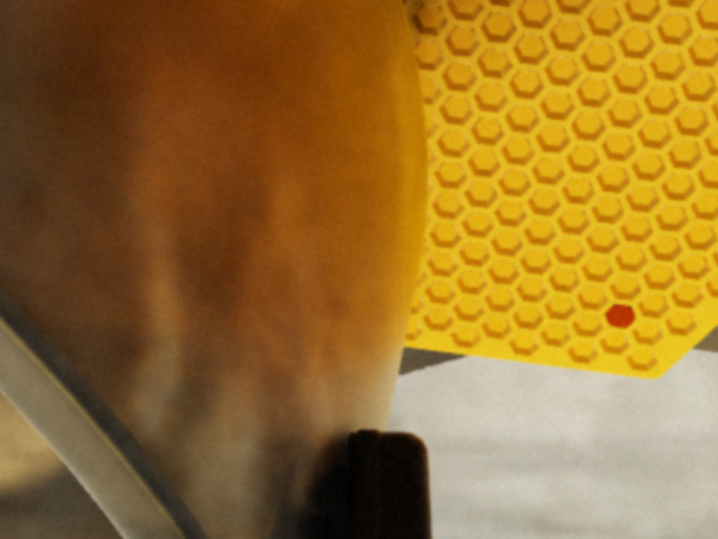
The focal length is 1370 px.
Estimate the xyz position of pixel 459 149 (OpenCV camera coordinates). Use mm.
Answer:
(16, -19, 219)

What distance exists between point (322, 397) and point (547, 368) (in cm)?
25.1

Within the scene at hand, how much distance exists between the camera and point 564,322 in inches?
9.21

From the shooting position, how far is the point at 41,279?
2.88 inches

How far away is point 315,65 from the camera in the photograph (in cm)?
11.6

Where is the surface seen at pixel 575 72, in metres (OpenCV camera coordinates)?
(0.033, -0.030, 0.207)

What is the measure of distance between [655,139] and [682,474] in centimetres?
17.4

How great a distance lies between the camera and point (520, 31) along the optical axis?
0.204 meters

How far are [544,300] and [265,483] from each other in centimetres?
14.7

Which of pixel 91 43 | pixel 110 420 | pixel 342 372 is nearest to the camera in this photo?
pixel 110 420

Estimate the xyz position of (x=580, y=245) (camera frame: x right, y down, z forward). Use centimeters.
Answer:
(3.6, -0.4, 22.5)

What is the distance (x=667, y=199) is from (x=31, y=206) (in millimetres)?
157

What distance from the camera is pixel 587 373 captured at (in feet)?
1.143

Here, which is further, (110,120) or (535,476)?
(535,476)

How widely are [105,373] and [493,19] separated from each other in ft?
0.461

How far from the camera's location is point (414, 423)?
0.368m

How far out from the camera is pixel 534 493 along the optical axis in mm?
376

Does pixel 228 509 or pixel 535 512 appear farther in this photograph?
pixel 535 512

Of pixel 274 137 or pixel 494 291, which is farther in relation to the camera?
pixel 494 291

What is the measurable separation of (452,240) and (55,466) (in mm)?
74

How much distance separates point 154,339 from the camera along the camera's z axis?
8.1 centimetres

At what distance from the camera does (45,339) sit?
0.208 feet

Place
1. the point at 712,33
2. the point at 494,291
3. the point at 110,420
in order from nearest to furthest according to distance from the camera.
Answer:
1. the point at 110,420
2. the point at 712,33
3. the point at 494,291
